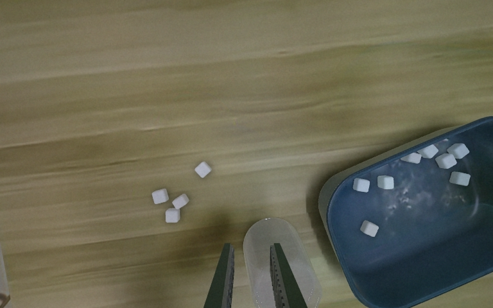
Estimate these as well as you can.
To aim the arm at the sugar cube at x=459, y=154, jog it 27.8 cm right and 6.8 cm up.
Moving straight along its axis, the tool tip reaches the level of the sugar cube at x=459, y=154 after 12.2 cm.
With respect to the gripper tips, the lateral displacement of the white sugar cube at x=369, y=227 is 15.9 cm right.
For a straight-on approach to the surface at x=7, y=7, shift the end effector 30.4 cm left and 25.2 cm up.
Aligning the TCP with the surface at x=470, y=236 requires a shift to the right.
For the fingertips to be even with the white sugar cube at x=369, y=227, the arm must advance 11.4 cm.
